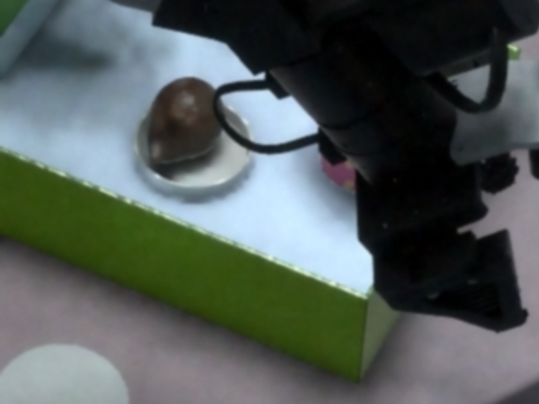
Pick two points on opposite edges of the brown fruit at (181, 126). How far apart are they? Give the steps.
Actual span ≈ 4.4 cm
Opposite edges: (173, 80), (188, 158)
Apparent span = √((188 − 173)² + (158 − 80)²) = 79 px
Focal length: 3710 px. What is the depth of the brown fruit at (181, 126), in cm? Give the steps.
Depth = focal length × actual span ÷ apparent span = 3710 × 4.4 ÷ 79 = 206.6 cm
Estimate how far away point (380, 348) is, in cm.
203.6
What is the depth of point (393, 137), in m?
1.753
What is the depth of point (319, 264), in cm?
206.2
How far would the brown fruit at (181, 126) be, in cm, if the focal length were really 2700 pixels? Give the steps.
Depth = focal length × actual span ÷ apparent span = 2700 × 4.4 ÷ 79 = 150.4 cm
